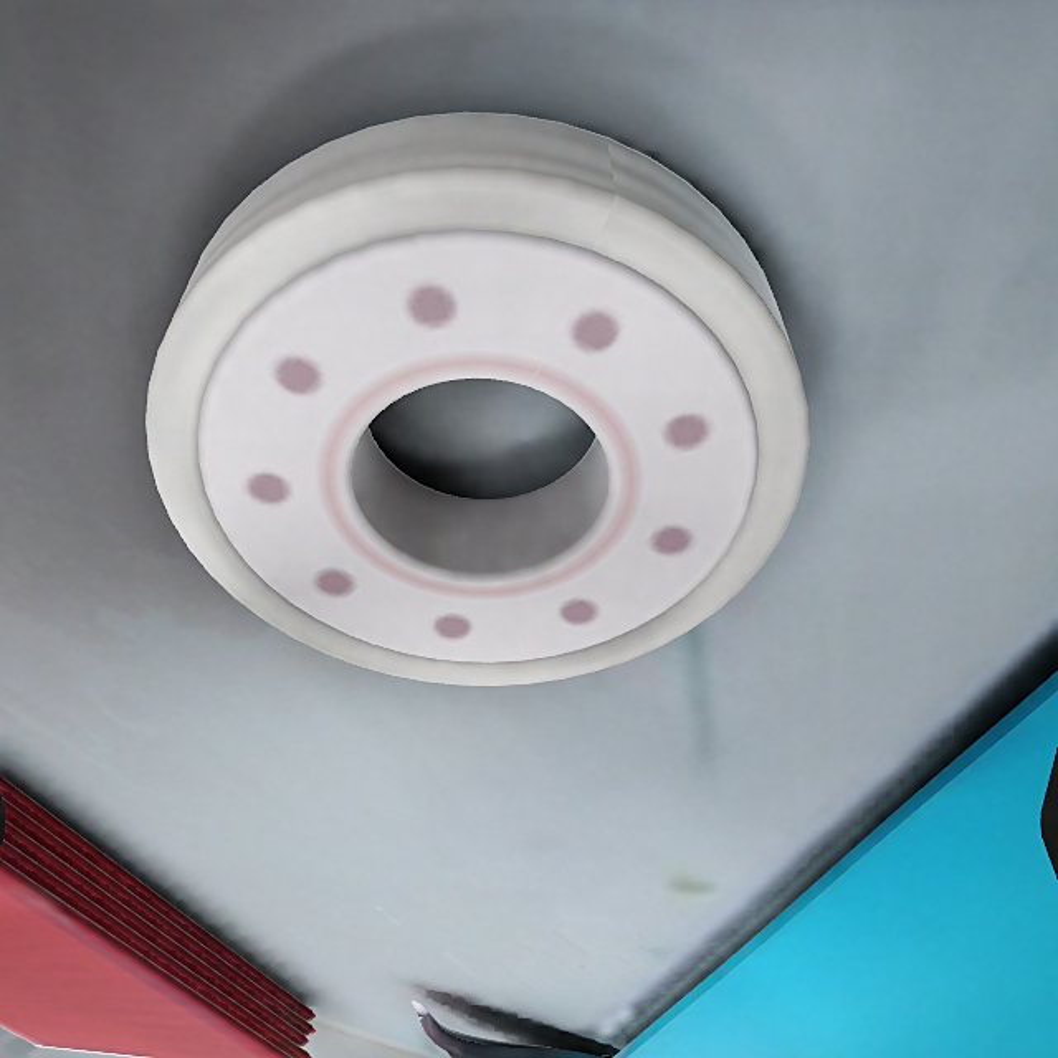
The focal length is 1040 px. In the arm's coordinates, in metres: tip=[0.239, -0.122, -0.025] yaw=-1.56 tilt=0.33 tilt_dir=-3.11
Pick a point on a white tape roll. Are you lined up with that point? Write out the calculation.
White tape roll: pixel (338, 247)
Going straight down, the gripper lands at: (521, 467)
Gap right in the image ≈ -0.013 m
Gap up in the image ≈ 0.029 m
Image right, in the arm's axes = (cos(yaw), sin(yaw)) = (cos(-1.56), sin(-1.56)) = (0.011, -1.000)
Image up, in the arm's axes = (-sin(yaw), cos(yaw)) = (1.000, 0.011)
Move = gap right * image right + gap up * image up = -0.013 * (0.011, -1.000) + 0.029 * (1.000, 0.011) = (0.029, 0.013) m
Goal = tip + move = (0.239, -0.122) + (0.029, 0.013) = (0.268, -0.109) m
Distance to move = sqrt(0.029^2 + 0.013^2) = 0.032 m
Lined up (within 0.02 m)? 0.032 >= 0.02, so no
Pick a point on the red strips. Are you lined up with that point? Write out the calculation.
Red strips: pixel (146, 948)
Going straight down, the gripper lands at: (521, 467)
Gap right in the image ≈ -0.054 m
Gap up in the image ≈ -0.080 m
Image right, in the arm's axes = (cos(yaw), sin(yaw)) = (cos(-1.56), sin(-1.56)) = (0.011, -1.000)
Image up, in the arm's axes = (-sin(yaw), cos(yaw)) = (1.000, 0.011)
Move = gap right * image right + gap up * image up = -0.054 * (0.011, -1.000) + (-0.080) * (1.000, 0.011) = (-0.081, 0.053) m
Goal = tip + move = (0.239, -0.122) + (-0.081, 0.053) = (0.158, -0.069) m
Distance to move = sqrt((-0.081)^2 + 0.053^2) = 0.097 m
Lined up (within 0.02 m)? 0.097 >= 0.02, so no
